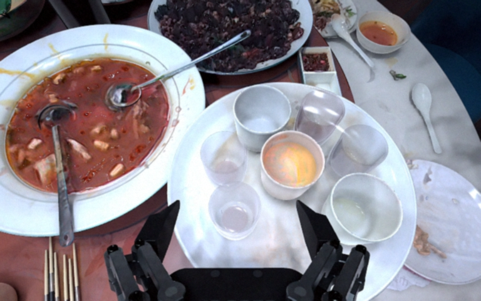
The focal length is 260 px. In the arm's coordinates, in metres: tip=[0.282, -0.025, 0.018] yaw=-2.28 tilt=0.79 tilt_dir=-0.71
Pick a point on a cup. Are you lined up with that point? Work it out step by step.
Cup: pixel (287, 177)
Where the gripper would land if lowered straight down: (238, 224)
Error right in the image ≈ 0.057 m
Error up in the image ≈ 0.047 m
Image right, in the arm's axes = (cos(yaw), sin(yaw)) = (cos(-2.28), sin(-2.28)) = (-0.651, -0.759)
Image up, in the arm's axes = (-sin(yaw), cos(yaw)) = (0.759, -0.651)
Move = error right · image right + error up · image up = 0.057 · (-0.651, -0.759) + 0.047 · (0.759, -0.651) = (-0.001, -0.074) m
New position = tip + move = (0.282, -0.025) + (-0.001, -0.074) = (0.281, -0.099) m
Distance to move = √((-0.001)² + (-0.074)²) = 0.074 m
Lined up (within 0.02 m)? 0.074 ≥ 0.02, so no
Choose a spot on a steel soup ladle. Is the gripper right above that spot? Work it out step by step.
Steel soup ladle: pixel (64, 238)
Where the gripper would land if lowered straight down: (238, 224)
Error right in the image ≈ -0.210 m
Error up in the image ≈ -0.016 m
Image right, in the arm's axes = (cos(yaw), sin(yaw)) = (cos(-2.28), sin(-2.28)) = (-0.651, -0.759)
Image up, in the arm's axes = (-sin(yaw), cos(yaw)) = (0.759, -0.651)
Move = error right · image right + error up · image up = -0.210 · (-0.651, -0.759) + (-0.016) · (0.759, -0.651) = (0.125, 0.170) m
New position = tip + move = (0.282, -0.025) + (0.125, 0.170) = (0.407, 0.145) m
Distance to move = √(0.125² + 0.170²) = 0.211 m
Lined up (within 0.02 m)? 0.211 ≥ 0.02, so no
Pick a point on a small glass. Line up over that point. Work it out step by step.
Small glass: pixel (370, 143)
Where the gripper would land if lowered straight down: (238, 224)
Error right in the image ≈ 0.166 m
Error up in the image ≈ 0.094 m
Image right, in the arm's axes = (cos(yaw), sin(yaw)) = (cos(-2.28), sin(-2.28)) = (-0.651, -0.759)
Image up, in the arm's axes = (-sin(yaw), cos(yaw)) = (0.759, -0.651)
Move = error right · image right + error up · image up = 0.166 · (-0.651, -0.759) + 0.094 · (0.759, -0.651) = (-0.037, -0.187) m
New position = tip + move = (0.282, -0.025) + (-0.037, -0.187) = (0.245, -0.212) m
Distance to move = √((-0.037)² + (-0.187)²) = 0.191 m
Lined up before moving (within 0.02 m)? 0.191 ≥ 0.02, so no
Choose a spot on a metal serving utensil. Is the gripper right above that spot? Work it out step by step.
Metal serving utensil: pixel (237, 39)
Where the gripper would land if lowered straight down: (238, 224)
Error right in the image ≈ -0.003 m
Error up in the image ≈ 0.300 m
Image right, in the arm's axes = (cos(yaw), sin(yaw)) = (cos(-2.28), sin(-2.28)) = (-0.651, -0.759)
Image up, in the arm's axes = (-sin(yaw), cos(yaw)) = (0.759, -0.651)
Move = error right · image right + error up · image up = -0.003 · (-0.651, -0.759) + 0.300 · (0.759, -0.651) = (0.230, -0.193) m
New position = tip + move = (0.282, -0.025) + (0.230, -0.193) = (0.512, -0.218) m
Distance to move = √(0.230² + (-0.193)²) = 0.300 m
Lined up (within 0.02 m)? 0.300 ≥ 0.02, so no
